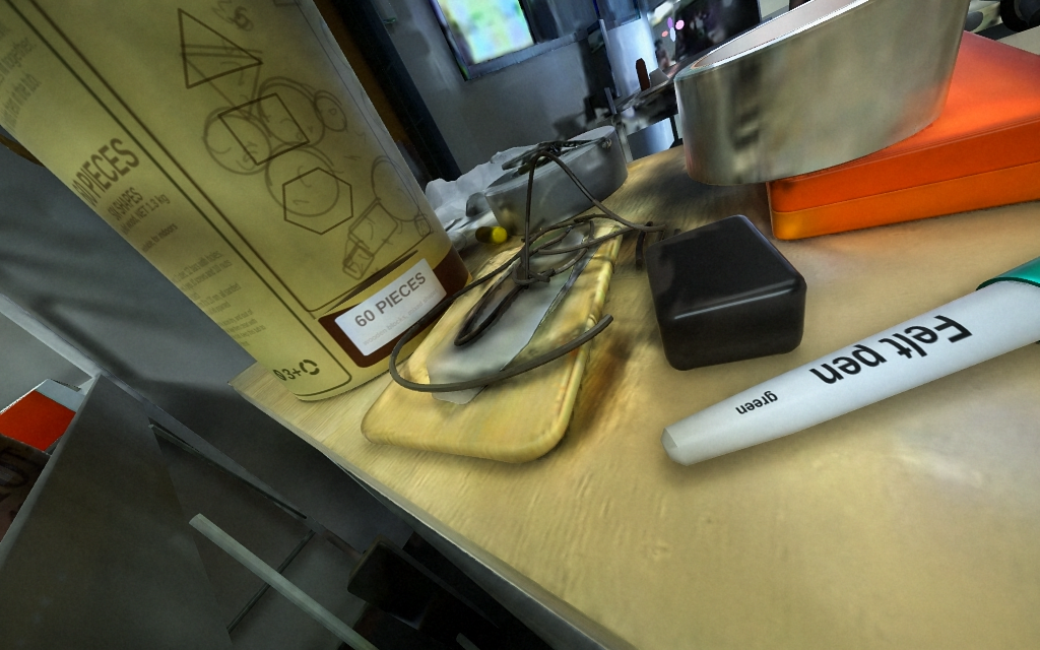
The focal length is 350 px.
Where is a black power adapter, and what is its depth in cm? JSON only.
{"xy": [745, 280], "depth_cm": 10.9}
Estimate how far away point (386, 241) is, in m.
0.222
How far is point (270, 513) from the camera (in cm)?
95.0
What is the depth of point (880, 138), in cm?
12.6
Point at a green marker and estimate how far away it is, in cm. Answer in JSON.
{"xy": [834, 382], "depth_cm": 8.6}
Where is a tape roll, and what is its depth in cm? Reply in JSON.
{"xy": [874, 60], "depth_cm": 11.3}
